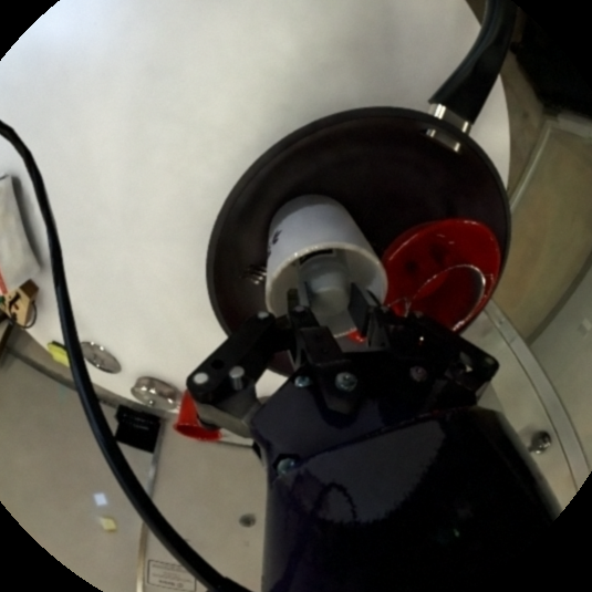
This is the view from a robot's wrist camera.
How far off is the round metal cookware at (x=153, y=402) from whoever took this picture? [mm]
393 millimetres.
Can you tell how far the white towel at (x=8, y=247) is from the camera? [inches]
6.1 inches.
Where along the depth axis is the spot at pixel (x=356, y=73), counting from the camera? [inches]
5.6 inches.
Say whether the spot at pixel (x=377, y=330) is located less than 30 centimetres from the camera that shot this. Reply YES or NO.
YES.
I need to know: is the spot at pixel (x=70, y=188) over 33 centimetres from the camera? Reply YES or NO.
NO.
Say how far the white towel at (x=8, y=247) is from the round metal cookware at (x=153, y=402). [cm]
36.7 centimetres.
